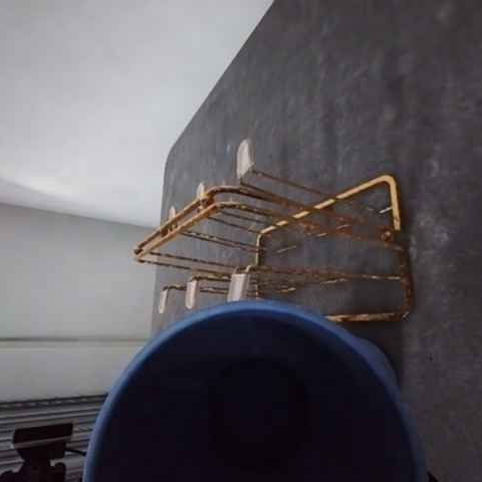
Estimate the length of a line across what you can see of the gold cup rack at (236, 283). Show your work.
Physical span ≈ 18.9 cm
Opposite edges: (163, 224), (392, 234)
Span in pixels = √((392 - 163)² + (234 - 224)²) = 229 px
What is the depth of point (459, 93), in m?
0.27
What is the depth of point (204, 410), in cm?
17.4
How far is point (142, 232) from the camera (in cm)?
164.7
